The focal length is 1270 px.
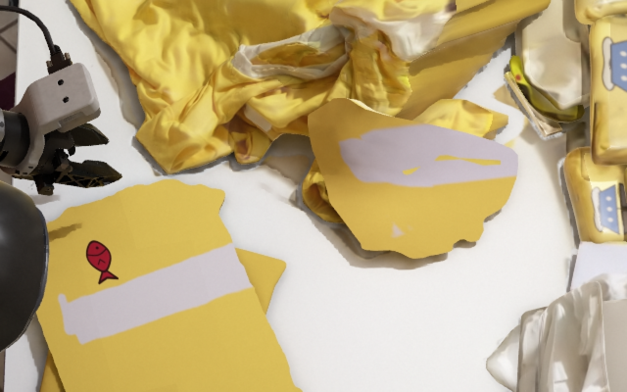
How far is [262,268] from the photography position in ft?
4.13

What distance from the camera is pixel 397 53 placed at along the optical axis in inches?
49.86

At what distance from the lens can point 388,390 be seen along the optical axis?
1235 mm

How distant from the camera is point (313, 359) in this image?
48.62 inches

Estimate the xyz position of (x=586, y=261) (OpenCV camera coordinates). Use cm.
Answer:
(28.8, 6.9, 134.3)

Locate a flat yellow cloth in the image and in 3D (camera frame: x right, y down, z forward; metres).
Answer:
[259, 267], at (-0.054, 0.070, 1.260)

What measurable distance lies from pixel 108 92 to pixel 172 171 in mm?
117

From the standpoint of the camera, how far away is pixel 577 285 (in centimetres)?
133.1

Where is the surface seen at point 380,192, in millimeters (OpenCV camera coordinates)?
(69, -4, 1311)

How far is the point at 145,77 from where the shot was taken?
4.361 feet

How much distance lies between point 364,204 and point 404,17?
0.19m

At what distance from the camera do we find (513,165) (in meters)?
1.40

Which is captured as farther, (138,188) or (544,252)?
(544,252)

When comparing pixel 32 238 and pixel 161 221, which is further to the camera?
pixel 161 221

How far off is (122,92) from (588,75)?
1.742 ft

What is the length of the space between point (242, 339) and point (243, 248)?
0.369ft

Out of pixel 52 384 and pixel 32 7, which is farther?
pixel 32 7

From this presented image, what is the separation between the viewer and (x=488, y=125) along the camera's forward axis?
54.58 inches
